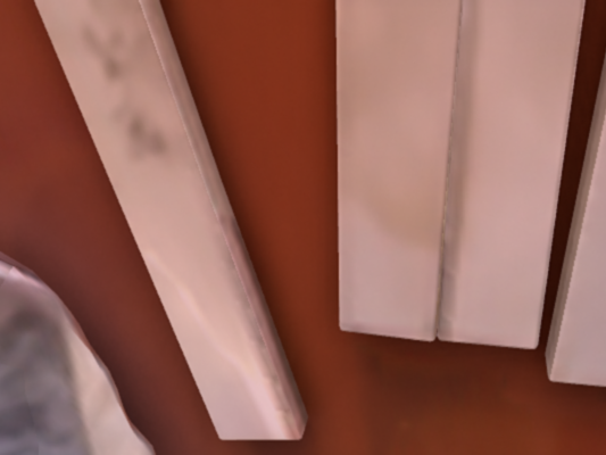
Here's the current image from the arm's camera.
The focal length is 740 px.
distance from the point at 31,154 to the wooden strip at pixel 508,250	3 inches
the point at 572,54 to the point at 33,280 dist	3 inches
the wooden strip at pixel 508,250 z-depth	4 inches
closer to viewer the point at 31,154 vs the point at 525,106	the point at 525,106
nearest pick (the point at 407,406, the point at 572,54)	the point at 572,54
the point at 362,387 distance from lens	5 inches
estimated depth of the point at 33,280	5 inches
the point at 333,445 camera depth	5 inches
